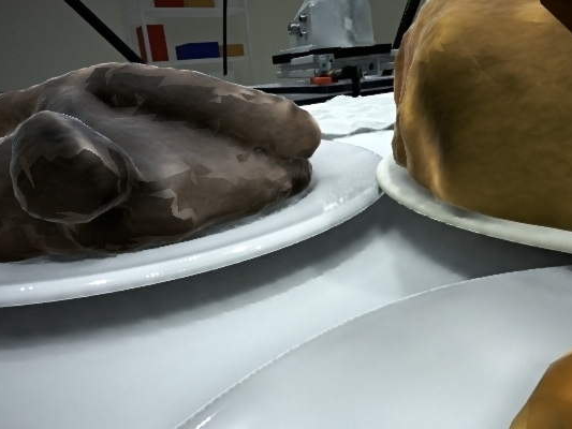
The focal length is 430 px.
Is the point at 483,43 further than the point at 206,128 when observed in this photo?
No

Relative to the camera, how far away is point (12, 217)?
0.119 metres

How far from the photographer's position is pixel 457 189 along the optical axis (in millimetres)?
88

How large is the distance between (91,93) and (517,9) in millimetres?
121

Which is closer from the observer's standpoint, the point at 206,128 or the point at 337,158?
the point at 206,128

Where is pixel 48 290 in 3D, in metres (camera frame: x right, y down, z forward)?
(-0.045, 0.015, 0.083)

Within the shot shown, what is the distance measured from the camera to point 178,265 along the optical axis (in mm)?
89

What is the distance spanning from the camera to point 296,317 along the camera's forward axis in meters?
0.087

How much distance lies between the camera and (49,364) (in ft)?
0.262

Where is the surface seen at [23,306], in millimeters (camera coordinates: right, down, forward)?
(-62, 22, 102)

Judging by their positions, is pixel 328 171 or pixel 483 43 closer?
pixel 483 43

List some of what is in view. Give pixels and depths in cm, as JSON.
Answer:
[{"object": "dark brown bread", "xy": [40, 190], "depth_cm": 9.9}]

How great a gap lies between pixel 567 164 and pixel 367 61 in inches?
36.43

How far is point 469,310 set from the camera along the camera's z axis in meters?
0.067

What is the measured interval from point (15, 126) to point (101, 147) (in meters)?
0.062

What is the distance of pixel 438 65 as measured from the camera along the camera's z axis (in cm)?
8.6

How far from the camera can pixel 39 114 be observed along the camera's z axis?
110 millimetres

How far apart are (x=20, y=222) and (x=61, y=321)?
0.136ft
